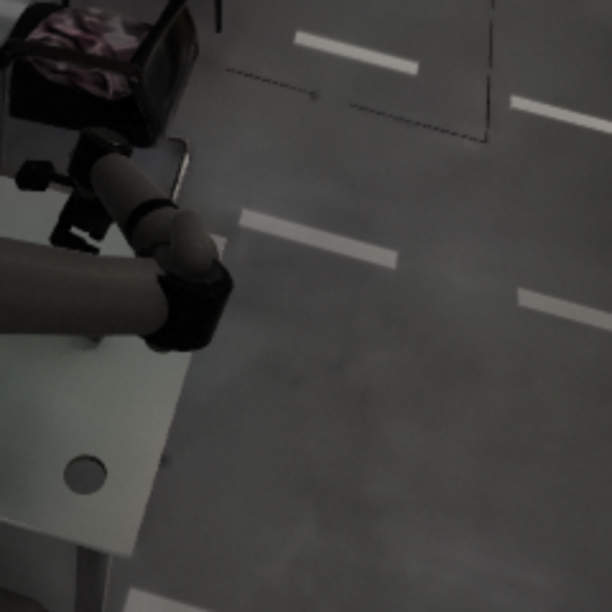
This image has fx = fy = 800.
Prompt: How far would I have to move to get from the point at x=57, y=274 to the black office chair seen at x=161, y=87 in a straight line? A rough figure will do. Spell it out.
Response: one hundred fifty-seven centimetres

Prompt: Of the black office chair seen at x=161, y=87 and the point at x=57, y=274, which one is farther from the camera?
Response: the black office chair seen at x=161, y=87

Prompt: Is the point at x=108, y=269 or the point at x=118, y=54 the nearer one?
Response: the point at x=108, y=269

